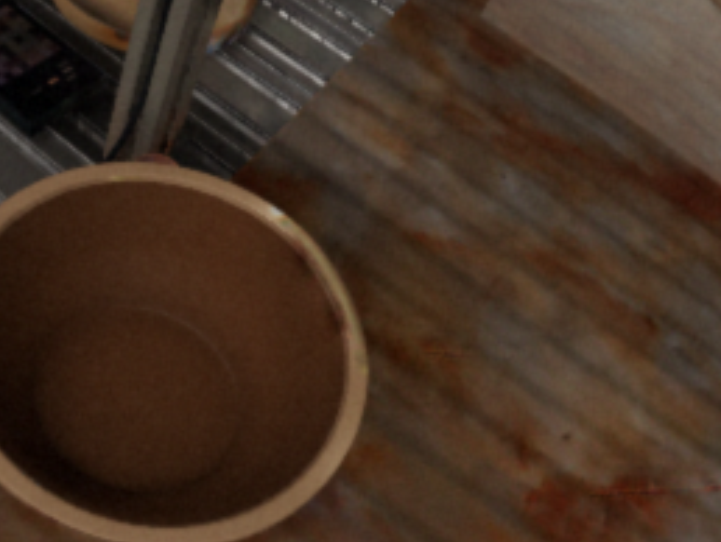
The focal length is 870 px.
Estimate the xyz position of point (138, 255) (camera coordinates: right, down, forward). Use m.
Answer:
(-0.116, -0.007, 0.444)

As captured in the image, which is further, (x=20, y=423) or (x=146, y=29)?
(x=146, y=29)

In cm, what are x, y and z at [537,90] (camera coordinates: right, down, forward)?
(14.7, -14.4, 69.0)

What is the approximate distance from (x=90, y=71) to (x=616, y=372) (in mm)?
391

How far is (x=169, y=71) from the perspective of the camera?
433 mm

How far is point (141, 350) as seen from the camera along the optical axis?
0.443m

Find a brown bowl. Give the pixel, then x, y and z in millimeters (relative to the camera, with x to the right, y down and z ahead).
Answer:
(183, 331), at (-94, 33, 458)

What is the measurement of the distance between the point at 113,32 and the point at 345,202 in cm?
19.2

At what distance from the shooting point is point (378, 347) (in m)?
0.501

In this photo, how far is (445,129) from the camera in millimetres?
624

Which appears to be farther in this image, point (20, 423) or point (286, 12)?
point (286, 12)

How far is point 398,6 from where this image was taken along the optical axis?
69.3 cm

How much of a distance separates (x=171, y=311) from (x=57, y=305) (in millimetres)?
63

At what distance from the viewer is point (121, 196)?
0.421 m

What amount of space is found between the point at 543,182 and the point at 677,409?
0.630ft

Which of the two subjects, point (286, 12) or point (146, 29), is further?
point (286, 12)

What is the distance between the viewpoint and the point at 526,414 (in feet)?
1.670

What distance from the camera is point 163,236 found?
0.443 metres
